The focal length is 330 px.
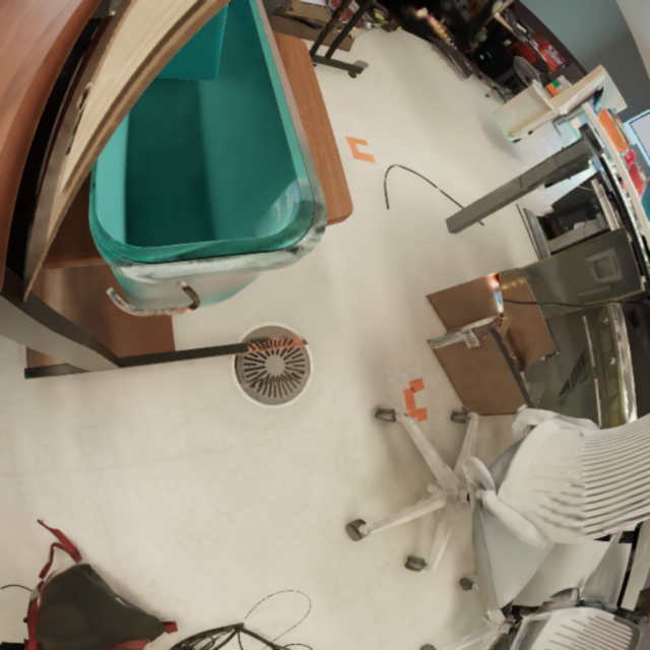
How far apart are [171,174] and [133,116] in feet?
0.312

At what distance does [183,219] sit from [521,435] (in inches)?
37.52

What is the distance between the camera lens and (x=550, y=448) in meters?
0.578

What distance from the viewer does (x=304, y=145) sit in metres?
0.163

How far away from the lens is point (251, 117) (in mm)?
188

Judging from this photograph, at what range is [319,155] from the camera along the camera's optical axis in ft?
1.189

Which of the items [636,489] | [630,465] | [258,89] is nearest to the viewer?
[258,89]

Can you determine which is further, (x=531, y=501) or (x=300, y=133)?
(x=531, y=501)

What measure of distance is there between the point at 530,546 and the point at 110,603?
107.5 cm

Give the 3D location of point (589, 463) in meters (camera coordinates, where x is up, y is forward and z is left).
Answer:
(-0.281, 0.471, -0.537)

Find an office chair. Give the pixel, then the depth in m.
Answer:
[564,503], 0.445 m

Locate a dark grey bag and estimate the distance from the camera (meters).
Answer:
(105, 623), 0.403 meters

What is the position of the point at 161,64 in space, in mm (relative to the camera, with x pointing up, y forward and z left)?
(75, 65, 47)

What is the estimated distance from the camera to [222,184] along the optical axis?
242 millimetres

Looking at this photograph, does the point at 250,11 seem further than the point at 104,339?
No

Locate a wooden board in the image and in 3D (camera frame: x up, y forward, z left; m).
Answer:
[131,59], at (0.100, 0.079, 0.073)

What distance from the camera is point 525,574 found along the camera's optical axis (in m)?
0.594

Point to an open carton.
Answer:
(488, 316)

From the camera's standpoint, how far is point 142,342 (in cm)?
72.3

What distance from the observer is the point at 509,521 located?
0.488 m

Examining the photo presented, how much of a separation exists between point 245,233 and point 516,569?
95.3 cm
